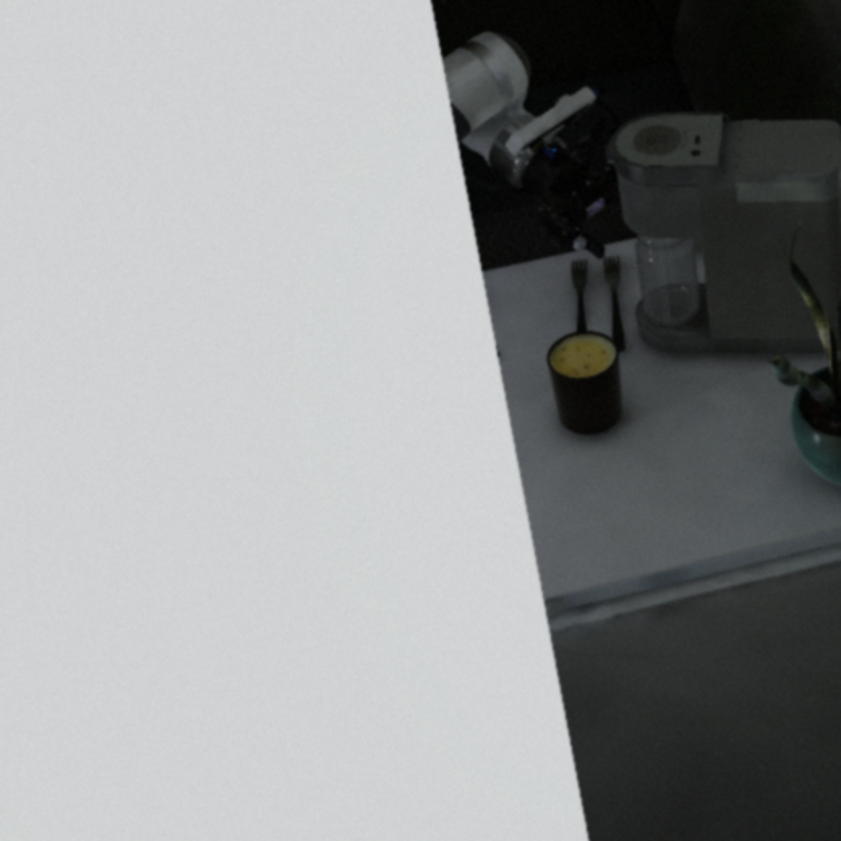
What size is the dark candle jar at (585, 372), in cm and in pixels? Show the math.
Actual span ≈ 12.9 cm
Edges: (578, 332), (598, 434)
Apparent span = √((598 − 578)² + (434 − 332)²) = 104 px
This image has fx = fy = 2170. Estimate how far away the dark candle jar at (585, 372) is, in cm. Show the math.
Depth = focal length × actual span ÷ apparent span = 2170 × 12.9 ÷ 104 = 269.2 cm
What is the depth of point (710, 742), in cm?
271.9
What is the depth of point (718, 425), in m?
2.710
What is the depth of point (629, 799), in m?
2.751
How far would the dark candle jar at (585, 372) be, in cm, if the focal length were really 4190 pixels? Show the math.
Depth = focal length × actual span ÷ apparent span = 4190 × 12.9 ÷ 104 = 519.7 cm
